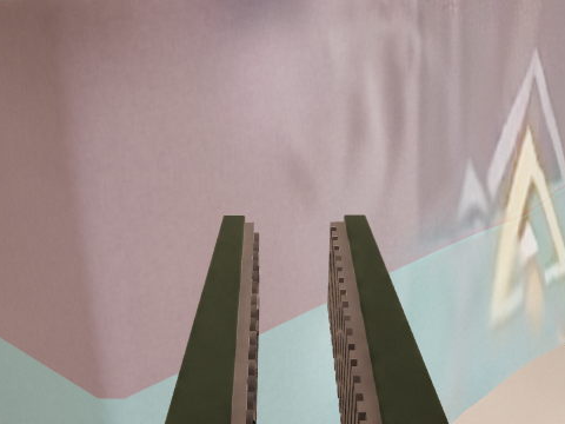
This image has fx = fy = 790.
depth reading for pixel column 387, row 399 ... 11.5 cm
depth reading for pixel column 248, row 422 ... 11.5 cm
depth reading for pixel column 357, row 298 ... 14.2 cm
